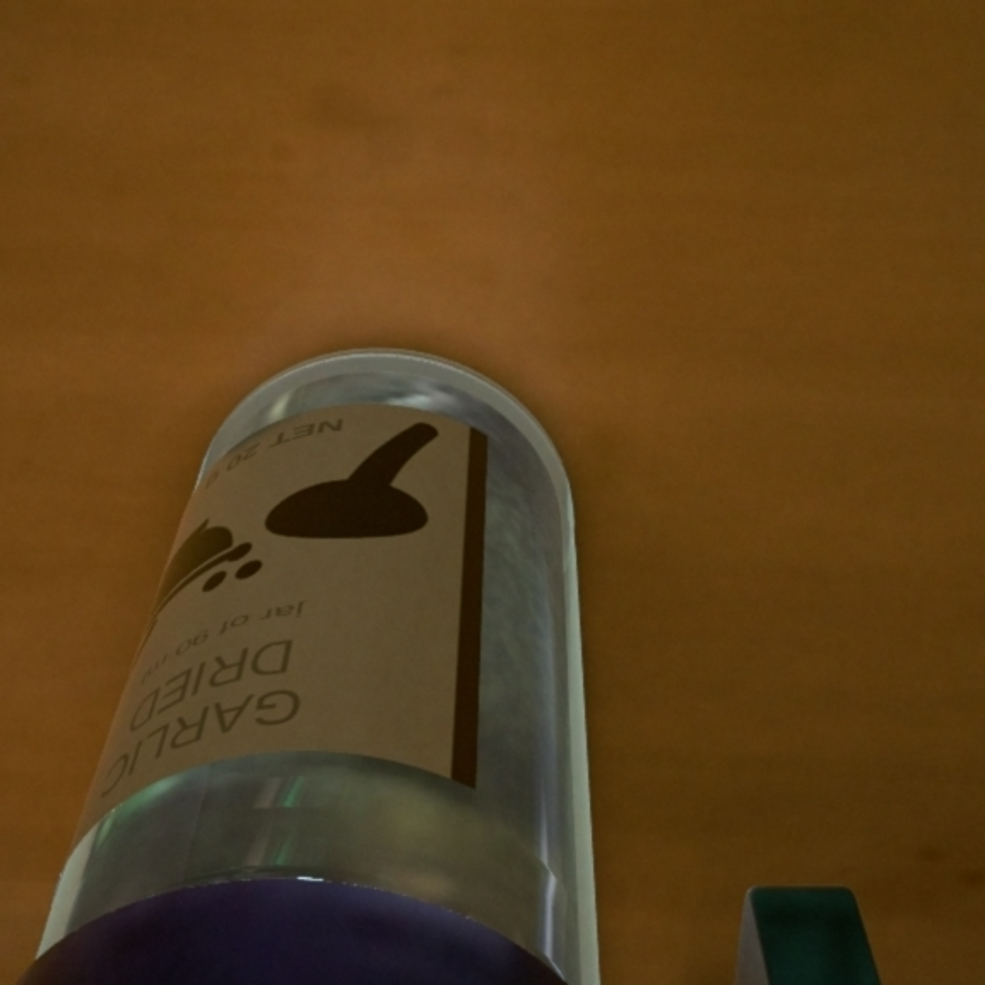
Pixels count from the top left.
To be in line with the spot at pixel <746, 484>, the fingertips should slide 0.04 m to the right.
The distance from the fingertips to the spot at pixel <761, 443> is 0.08 m.
The straight-line distance between the gripper tips and the spot at pixel <960, 727> is 0.10 m.
The spot at pixel <746, 484> is at a depth of 0.17 m.
